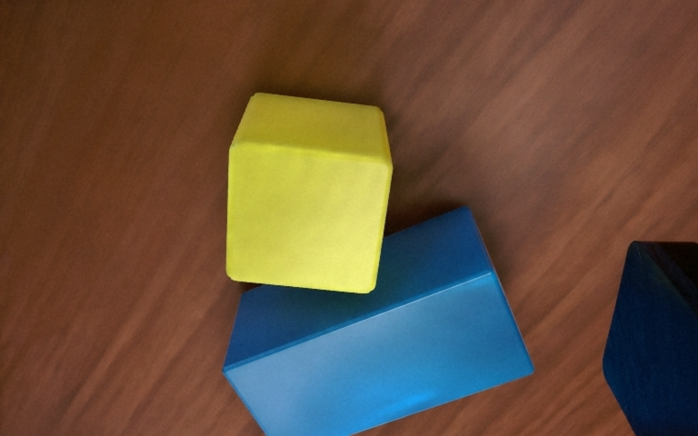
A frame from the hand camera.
Let me know the depth of the yellow cube at (313,210). (Unit: metres) Return JSON.
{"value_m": 0.116}
Let me know the depth of the surface at (114,207). (Unit: metres) Return JSON.
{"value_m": 0.149}
Let me know the depth of the surface at (197,110). (Unit: metres) Return JSON.
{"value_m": 0.139}
Let me know the depth of the surface at (664,217). (Unit: metres) Return JSON.
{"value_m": 0.152}
Let me know the depth of the surface at (674,401). (Unit: metres) Return JSON.
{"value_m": 0.068}
Let me know the depth of the surface at (605,368). (Unit: metres) Return JSON.
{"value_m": 0.086}
How much distance separates the camera from the surface at (136,69) in metres? Return JSON.
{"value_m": 0.135}
